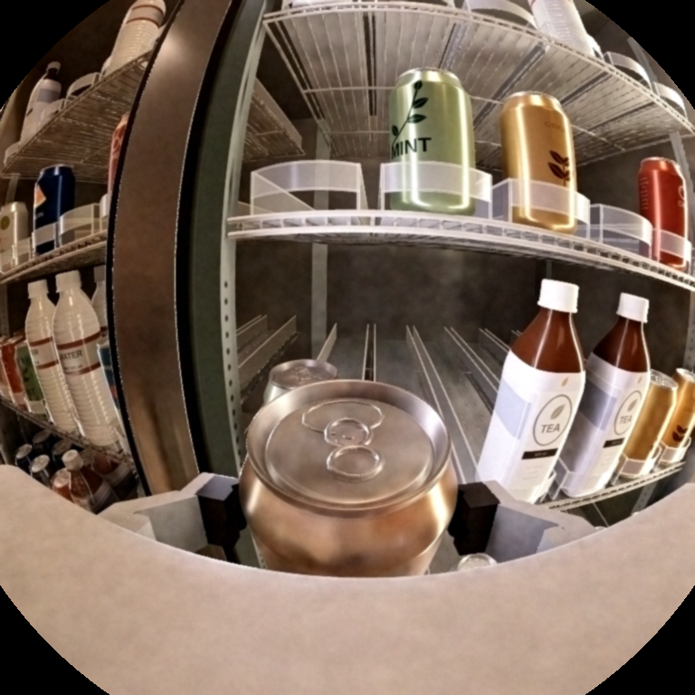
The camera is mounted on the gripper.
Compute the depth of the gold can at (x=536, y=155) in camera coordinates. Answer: Looks like 14.9 cm.
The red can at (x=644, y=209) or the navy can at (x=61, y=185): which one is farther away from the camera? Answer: It's the navy can.
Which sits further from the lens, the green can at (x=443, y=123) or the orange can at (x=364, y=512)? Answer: The green can, by depth.
